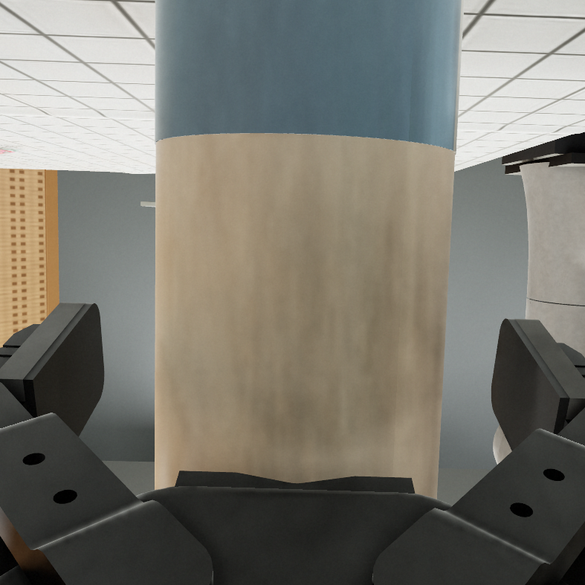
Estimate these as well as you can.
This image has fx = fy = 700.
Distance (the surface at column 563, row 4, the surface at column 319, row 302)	0.141 m.
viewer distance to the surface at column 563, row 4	0.206 m.
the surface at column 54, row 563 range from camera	0.064 m.
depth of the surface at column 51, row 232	1.609 m.
